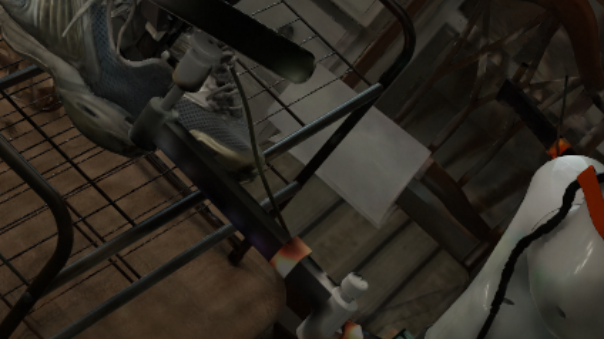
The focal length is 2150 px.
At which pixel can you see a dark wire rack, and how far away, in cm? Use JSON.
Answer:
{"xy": [60, 277], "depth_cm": 192.4}

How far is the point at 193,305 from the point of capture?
2608 millimetres

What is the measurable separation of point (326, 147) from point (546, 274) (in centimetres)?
52.8

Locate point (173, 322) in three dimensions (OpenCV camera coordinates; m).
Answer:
(-0.154, 0.183, 2.557)

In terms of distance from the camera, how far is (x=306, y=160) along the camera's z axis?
3721 millimetres

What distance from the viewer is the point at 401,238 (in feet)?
12.225

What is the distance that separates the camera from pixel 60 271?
1931mm

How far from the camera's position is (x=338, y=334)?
5.813 feet

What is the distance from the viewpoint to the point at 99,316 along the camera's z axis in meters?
2.224

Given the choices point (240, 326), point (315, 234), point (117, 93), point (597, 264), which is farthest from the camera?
point (315, 234)

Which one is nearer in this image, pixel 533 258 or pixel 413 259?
pixel 533 258

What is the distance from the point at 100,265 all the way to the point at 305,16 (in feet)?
4.839

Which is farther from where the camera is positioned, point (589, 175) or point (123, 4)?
point (589, 175)

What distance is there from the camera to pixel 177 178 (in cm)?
273.2

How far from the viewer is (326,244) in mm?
3561

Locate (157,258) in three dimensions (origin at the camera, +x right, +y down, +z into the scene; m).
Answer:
(-0.177, 0.109, 2.633)

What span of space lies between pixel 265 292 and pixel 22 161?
0.912 metres

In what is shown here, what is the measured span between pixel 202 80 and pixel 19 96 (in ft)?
3.191
